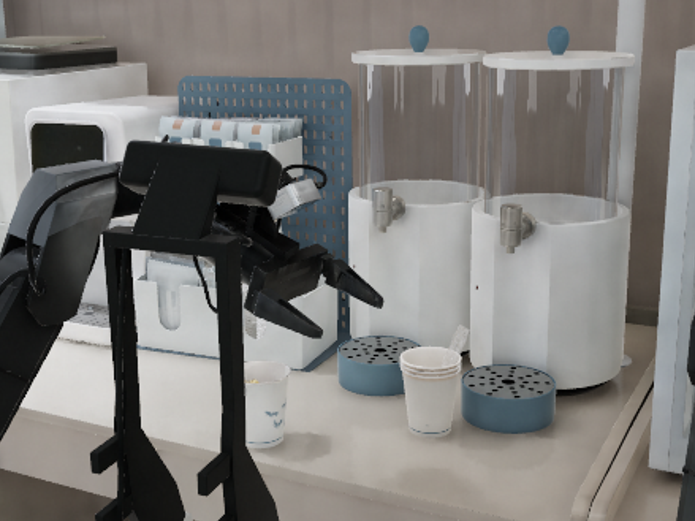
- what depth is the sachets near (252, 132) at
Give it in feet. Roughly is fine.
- That's 5 ft.
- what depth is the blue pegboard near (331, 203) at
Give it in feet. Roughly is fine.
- That's 5 ft.
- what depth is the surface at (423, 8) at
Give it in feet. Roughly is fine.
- That's 5 ft.
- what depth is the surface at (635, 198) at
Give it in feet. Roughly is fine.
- That's 5 ft.
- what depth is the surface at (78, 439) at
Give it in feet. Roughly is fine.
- That's 4 ft.
